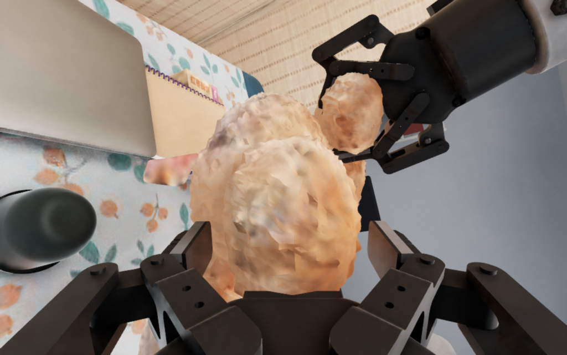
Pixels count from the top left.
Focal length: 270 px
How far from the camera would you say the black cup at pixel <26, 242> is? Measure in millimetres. 233 mm
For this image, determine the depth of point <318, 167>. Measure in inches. 4.4 in
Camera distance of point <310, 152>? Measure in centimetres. 11.7 cm
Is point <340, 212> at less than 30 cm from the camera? yes
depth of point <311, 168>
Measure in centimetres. 11.0 cm
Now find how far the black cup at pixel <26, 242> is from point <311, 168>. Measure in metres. 0.270 m
